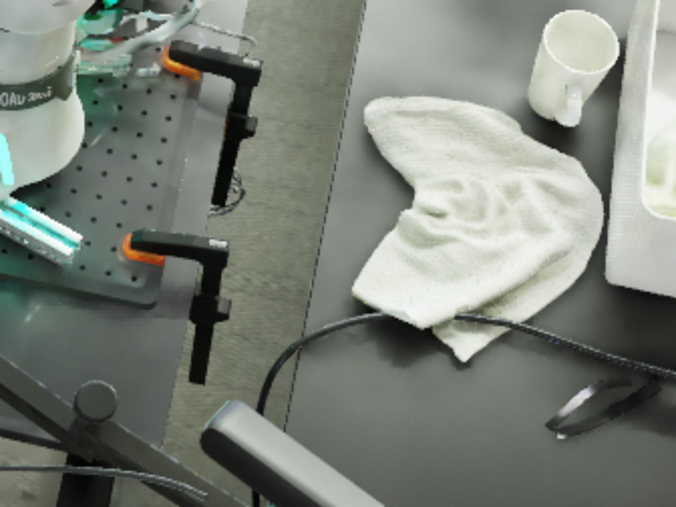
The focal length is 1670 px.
Question: Need depth of the black strap at (x=588, y=393) from the camera. (in m) Format: JSON
Answer: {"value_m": 1.68}

Question: I'm checking: the white cup at (x=556, y=93) further than 3.3 m from the camera? Format: JSON
Answer: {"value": false}

Question: In three-dimensional space, how far apart are the surface at (x=21, y=266) and the black strap at (x=588, y=393)? (in m) Format: JSON
Answer: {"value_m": 0.58}

Question: dist the white cup at (x=556, y=93) to the surface at (x=449, y=345)? (in m) Format: JSON
Answer: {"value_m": 0.31}

Question: Report the depth value at the surface at (x=395, y=310). (in m) Format: JSON
Answer: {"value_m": 1.66}

Question: How far away from the viewer does the surface at (x=21, y=266) sit? (in m) Format: JSON
Answer: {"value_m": 1.57}

Question: How far away does the surface at (x=449, y=345) sit from the point where this was shot? (in m) Format: JSON
Answer: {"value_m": 1.68}

